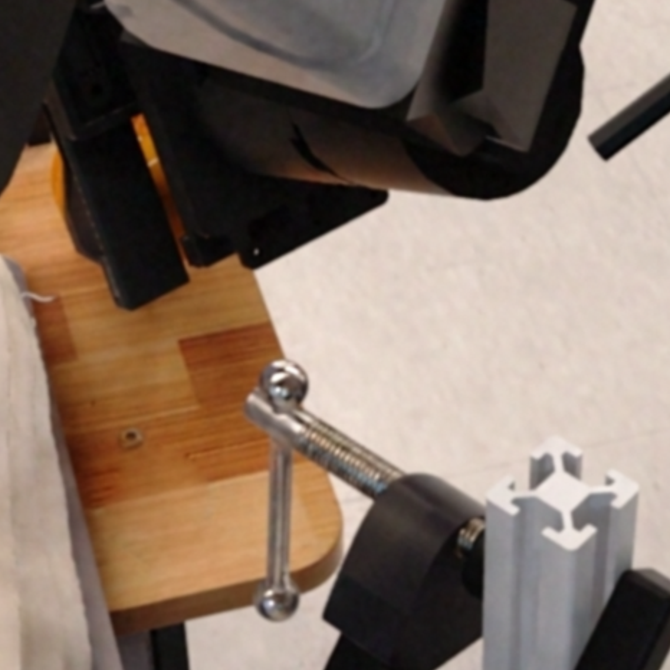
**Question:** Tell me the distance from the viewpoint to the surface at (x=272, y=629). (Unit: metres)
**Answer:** About 1.4 meters.

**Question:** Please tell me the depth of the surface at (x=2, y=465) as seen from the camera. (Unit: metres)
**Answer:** It's about 0.7 meters away.

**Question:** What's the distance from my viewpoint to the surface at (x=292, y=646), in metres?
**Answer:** Its depth is about 1.4 meters.

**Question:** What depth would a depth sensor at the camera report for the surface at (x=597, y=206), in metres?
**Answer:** It's about 1.6 meters away.

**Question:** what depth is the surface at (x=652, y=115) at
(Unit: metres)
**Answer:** Maybe 0.3 meters.

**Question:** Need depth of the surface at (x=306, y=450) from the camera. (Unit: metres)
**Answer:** The surface at (x=306, y=450) sits about 0.5 meters away.

